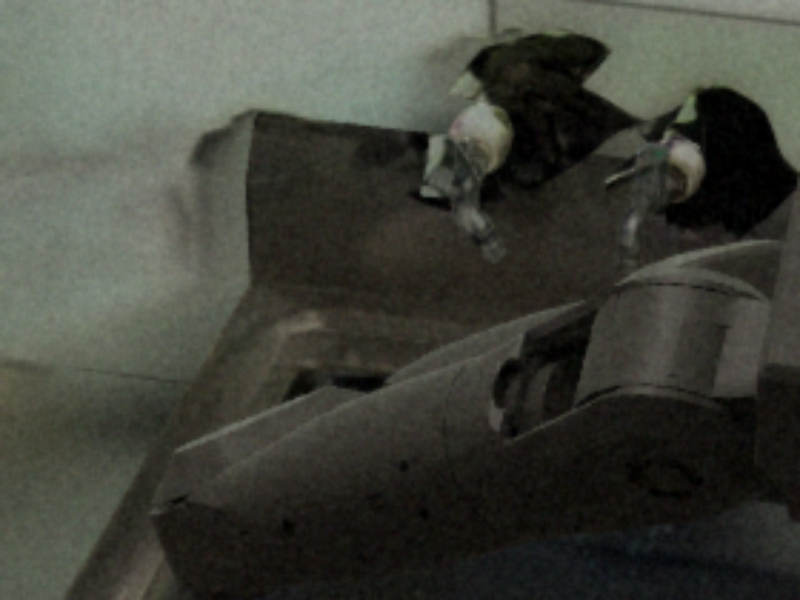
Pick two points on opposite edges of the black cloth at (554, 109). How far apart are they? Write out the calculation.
Actual size ≈ 10.6 cm
Edge pixels: (515, 40), (582, 159)
Size in pixels = √((582 - 515)² + (159 - 40)²) = 137 px
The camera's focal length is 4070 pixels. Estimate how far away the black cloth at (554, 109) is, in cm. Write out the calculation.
Distance from the camera = focal length · actual size / size in pixels = 4070 · 10.6 / 137 = 314.9 cm
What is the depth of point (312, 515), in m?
2.433
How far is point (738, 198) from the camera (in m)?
3.078
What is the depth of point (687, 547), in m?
3.192
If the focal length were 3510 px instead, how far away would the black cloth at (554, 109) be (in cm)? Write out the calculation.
Distance from the camera = focal length · actual size / size in pixels = 3510 · 10.6 / 137 = 271.6 cm
